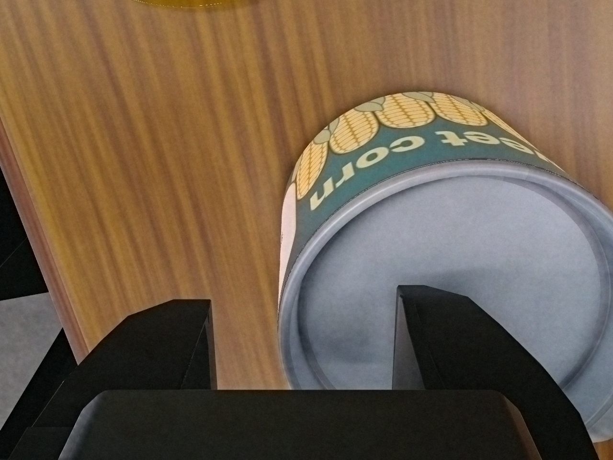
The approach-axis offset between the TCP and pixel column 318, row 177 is 3.0 cm.
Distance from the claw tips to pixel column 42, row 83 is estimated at 9.1 cm.
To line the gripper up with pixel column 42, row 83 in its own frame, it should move 6.0 cm to the left and 3.4 cm up.
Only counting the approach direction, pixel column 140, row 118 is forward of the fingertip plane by 5.9 cm.
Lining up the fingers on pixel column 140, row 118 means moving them 3.9 cm to the left and 2.6 cm up.
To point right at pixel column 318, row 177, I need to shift 0.3 cm to the right and 2.1 cm up.
